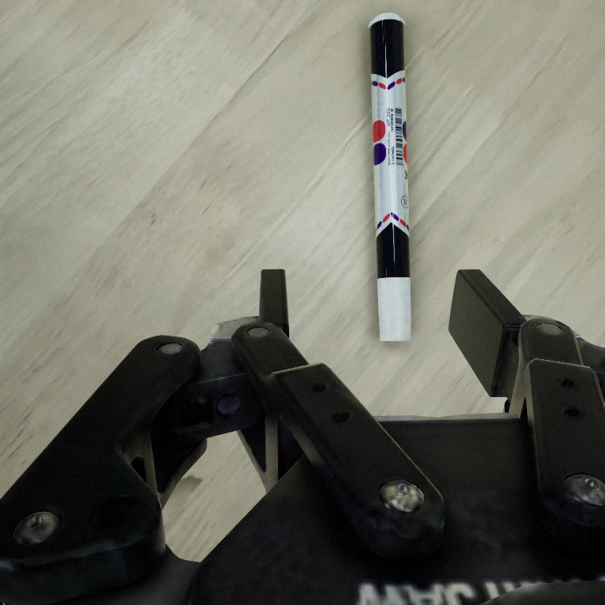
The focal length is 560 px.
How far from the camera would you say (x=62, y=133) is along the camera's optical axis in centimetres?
25.3

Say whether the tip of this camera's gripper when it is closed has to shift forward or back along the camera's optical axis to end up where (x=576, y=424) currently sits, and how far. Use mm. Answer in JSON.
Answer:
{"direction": "back", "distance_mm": 85}

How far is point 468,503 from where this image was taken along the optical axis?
3.23 inches

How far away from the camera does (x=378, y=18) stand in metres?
0.248

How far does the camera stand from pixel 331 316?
0.255 metres

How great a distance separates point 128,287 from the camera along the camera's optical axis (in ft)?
0.824

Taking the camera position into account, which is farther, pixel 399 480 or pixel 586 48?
pixel 586 48

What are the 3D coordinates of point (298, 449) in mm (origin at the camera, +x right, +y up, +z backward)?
(-1, -27, -105)

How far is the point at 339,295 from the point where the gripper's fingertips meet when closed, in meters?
0.082

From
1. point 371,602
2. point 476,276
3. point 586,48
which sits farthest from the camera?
point 586,48

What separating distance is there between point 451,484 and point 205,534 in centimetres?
19.0

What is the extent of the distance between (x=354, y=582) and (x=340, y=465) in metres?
0.015

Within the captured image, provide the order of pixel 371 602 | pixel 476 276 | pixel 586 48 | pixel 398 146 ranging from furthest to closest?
pixel 586 48, pixel 398 146, pixel 476 276, pixel 371 602

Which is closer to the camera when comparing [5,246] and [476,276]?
[476,276]

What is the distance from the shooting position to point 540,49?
0.874 feet

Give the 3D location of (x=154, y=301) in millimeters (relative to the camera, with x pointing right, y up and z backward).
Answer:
(-66, 1, -252)

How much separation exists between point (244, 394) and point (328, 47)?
19.8cm

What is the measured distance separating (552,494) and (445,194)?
0.202 m

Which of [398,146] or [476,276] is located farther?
[398,146]

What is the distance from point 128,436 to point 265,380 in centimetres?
2.7

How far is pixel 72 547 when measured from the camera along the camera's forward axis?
0.072 metres

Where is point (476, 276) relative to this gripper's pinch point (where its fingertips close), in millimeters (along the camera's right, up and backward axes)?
(30, 5, 12)

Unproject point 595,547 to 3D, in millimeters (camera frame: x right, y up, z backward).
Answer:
(38, -32, -73)

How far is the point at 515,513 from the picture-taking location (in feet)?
0.264

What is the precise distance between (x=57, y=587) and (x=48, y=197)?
0.702 feet

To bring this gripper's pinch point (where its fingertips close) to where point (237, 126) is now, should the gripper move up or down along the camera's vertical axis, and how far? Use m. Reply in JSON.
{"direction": "up", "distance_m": 0.078}

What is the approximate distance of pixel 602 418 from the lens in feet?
0.296
